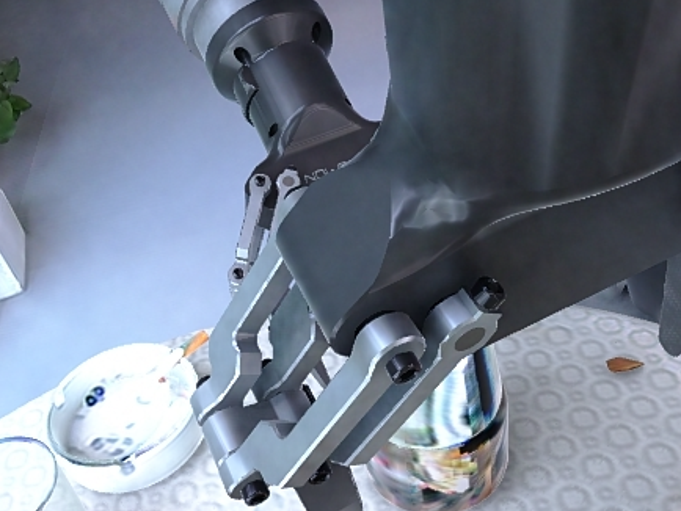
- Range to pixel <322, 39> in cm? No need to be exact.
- 41 cm
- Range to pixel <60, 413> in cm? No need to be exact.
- 44 cm
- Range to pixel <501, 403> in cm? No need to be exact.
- 36 cm
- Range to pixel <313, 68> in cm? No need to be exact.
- 39 cm
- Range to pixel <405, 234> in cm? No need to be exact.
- 11 cm
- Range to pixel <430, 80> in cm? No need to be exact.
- 10 cm
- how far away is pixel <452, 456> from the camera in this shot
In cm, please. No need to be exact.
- 34 cm
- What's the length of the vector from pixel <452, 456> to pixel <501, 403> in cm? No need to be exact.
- 4 cm
